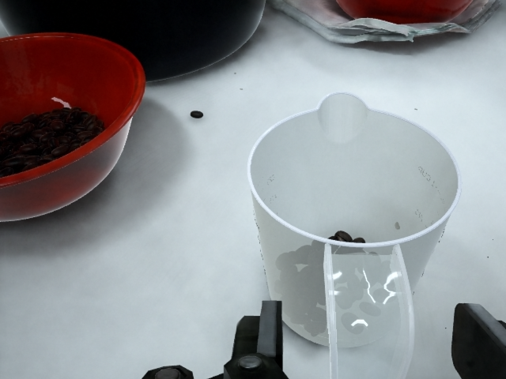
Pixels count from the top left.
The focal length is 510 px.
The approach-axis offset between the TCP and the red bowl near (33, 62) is 21 cm.
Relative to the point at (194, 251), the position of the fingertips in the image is lower.
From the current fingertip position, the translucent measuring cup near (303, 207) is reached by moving 1 cm to the left, 2 cm up and 10 cm forward.
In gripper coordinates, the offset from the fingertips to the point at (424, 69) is 9 cm to the right, 9 cm up and 27 cm forward.
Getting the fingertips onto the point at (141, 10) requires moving 12 cm to the left, 13 cm up and 21 cm forward.
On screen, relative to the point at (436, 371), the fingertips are higher.
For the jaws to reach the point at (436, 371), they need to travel 4 cm to the right, 5 cm down and 5 cm forward.
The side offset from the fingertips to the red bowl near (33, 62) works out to 20 cm to the left.
